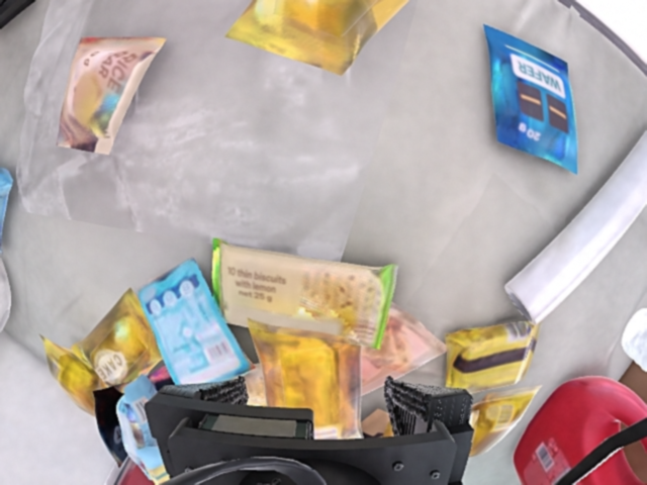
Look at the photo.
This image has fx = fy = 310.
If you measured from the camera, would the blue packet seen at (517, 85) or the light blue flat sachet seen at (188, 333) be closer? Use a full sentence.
Between the blue packet seen at (517, 85) and the light blue flat sachet seen at (188, 333), the one more in the foreground is the blue packet.

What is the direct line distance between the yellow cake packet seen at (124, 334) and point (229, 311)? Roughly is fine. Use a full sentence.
The vector from the yellow cake packet seen at (124, 334) to point (229, 311) has a length of 10 cm.

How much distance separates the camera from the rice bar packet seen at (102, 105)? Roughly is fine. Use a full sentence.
Measured from the camera, the rice bar packet seen at (102, 105) is 15 cm away.

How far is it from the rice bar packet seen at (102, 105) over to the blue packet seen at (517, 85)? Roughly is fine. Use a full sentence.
As the crow flies, the rice bar packet seen at (102, 105) to the blue packet seen at (517, 85) is 27 cm.

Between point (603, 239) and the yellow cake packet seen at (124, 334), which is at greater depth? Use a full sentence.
Between point (603, 239) and the yellow cake packet seen at (124, 334), the greater distance from the camera belongs to the yellow cake packet seen at (124, 334).

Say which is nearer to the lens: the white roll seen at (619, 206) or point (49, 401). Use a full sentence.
In the depth comparison of the white roll seen at (619, 206) and point (49, 401), the closer one is the white roll seen at (619, 206).

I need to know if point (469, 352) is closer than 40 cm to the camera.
yes

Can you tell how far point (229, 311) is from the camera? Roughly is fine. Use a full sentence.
The range from the camera to point (229, 311) is 20 cm.

